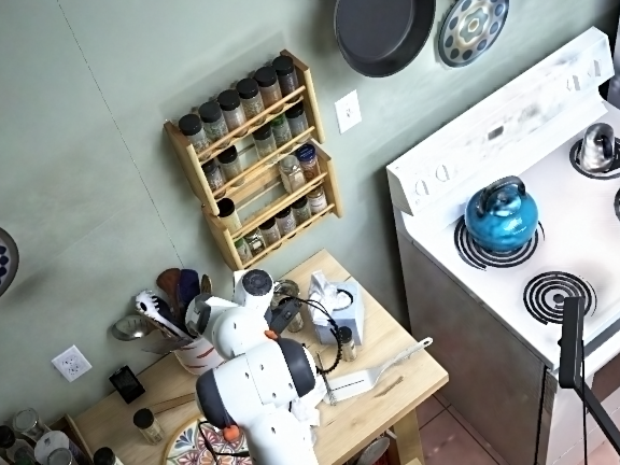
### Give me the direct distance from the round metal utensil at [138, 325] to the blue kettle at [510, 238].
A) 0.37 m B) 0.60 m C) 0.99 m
C

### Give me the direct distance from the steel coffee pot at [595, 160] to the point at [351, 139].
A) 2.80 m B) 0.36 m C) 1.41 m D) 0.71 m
D

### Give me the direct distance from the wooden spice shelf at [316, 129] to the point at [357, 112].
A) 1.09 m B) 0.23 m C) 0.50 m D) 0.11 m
B

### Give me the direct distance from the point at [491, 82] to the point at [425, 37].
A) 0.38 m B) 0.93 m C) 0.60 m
C

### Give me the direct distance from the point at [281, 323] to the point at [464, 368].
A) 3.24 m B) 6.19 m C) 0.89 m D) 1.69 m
C

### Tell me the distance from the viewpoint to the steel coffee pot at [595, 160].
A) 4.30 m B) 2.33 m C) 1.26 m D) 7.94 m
B

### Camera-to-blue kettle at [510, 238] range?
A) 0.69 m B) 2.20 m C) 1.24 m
B

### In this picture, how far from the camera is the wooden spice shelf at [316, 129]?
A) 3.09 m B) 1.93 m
B

